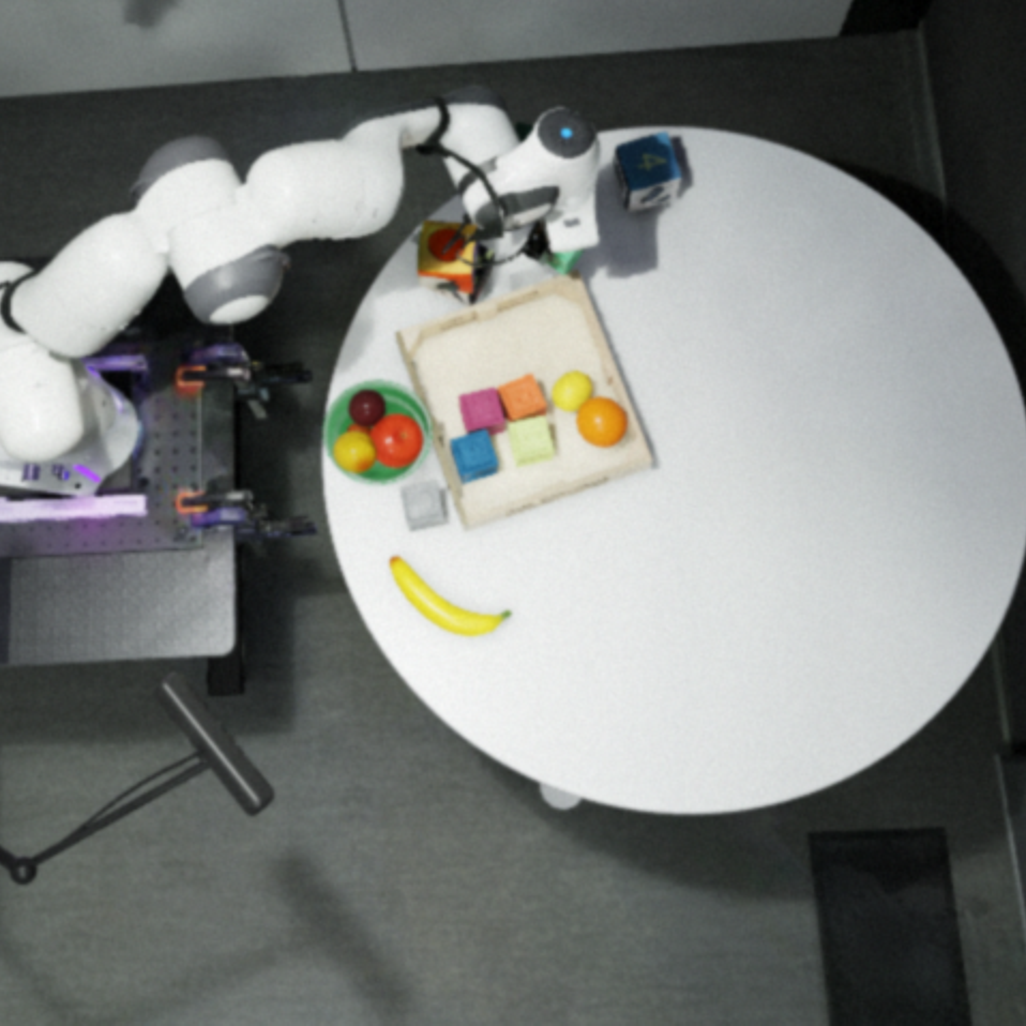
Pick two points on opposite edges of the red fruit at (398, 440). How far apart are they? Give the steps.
Physical size ≈ 7.8 cm
Opposite edges: (390, 413), (406, 466)
Apparent size = sqrt((406 - 390)^2 + (466 - 413)^2) = 55 px
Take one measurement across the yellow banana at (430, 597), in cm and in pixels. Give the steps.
Physical size ≈ 15.7 cm
Opposite edges: (394, 580), (496, 629)
Apparent size = sqrt((496 - 394)^2 + (629 - 580)^2) = 113 px
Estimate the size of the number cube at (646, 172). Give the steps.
Physical size ≈ 10.4 cm
Opposite edges: (638, 138), (655, 205)
Apparent size = sqrt((655 - 638)^2 + (205 - 138)^2) = 69 px
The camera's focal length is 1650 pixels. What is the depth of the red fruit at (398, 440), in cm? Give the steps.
Depth = focal length * physical size / apparent size = 1650 * 7.8 / 55 = 234.0 cm
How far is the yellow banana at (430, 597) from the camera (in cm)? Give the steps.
Depth = focal length * physical size / apparent size = 1650 * 15.7 / 113 = 229.2 cm
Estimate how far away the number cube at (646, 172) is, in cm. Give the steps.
Depth = focal length * physical size / apparent size = 1650 * 10.4 / 69 = 248.7 cm
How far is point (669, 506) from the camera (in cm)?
233.6
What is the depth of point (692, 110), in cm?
330.9
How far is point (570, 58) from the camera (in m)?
3.36
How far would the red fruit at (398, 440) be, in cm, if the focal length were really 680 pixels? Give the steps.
Depth = focal length * physical size / apparent size = 680 * 7.8 / 55 = 96.4 cm
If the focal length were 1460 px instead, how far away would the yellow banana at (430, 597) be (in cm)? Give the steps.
Depth = focal length * physical size / apparent size = 1460 * 15.7 / 113 = 202.8 cm
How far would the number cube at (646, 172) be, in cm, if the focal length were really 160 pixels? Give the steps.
Depth = focal length * physical size / apparent size = 160 * 10.4 / 69 = 24.1 cm
